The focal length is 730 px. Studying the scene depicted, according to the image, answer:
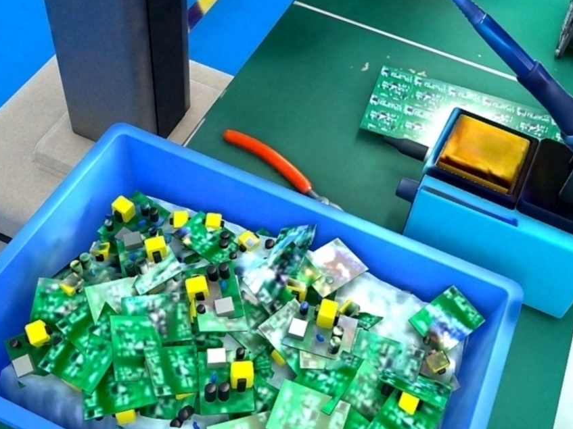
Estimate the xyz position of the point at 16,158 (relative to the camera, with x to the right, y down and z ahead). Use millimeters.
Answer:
(-480, -100, 1318)

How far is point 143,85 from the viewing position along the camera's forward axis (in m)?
1.15

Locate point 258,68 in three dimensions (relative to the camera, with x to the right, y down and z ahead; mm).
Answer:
(-30, -156, 782)

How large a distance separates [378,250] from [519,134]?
0.525 feet

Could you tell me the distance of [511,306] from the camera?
539 mm

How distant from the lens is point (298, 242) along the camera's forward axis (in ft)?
1.86

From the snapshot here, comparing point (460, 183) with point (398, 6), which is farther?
point (398, 6)

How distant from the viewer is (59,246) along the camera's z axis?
0.58 metres

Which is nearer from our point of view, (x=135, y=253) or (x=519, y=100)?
(x=135, y=253)

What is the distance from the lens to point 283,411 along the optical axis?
0.49 metres

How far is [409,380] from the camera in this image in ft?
1.67

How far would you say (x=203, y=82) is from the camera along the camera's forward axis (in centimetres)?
147.0

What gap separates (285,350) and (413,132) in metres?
0.29

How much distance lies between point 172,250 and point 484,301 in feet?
0.81

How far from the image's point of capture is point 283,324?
0.53 meters

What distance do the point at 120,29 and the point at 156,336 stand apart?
2.154ft

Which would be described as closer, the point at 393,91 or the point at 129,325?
the point at 129,325
